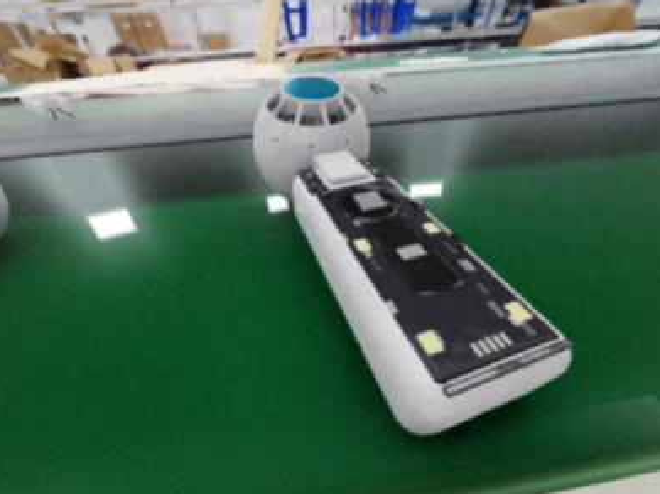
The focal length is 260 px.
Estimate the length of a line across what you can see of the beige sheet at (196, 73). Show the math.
Actual size ≈ 62.1 cm
Edge pixels: (22, 86), (293, 67)
Apparent size = √((293 - 22)² + (86 - 67)²) = 272 px
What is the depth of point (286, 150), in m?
0.122
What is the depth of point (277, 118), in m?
0.120
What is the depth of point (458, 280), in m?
0.071
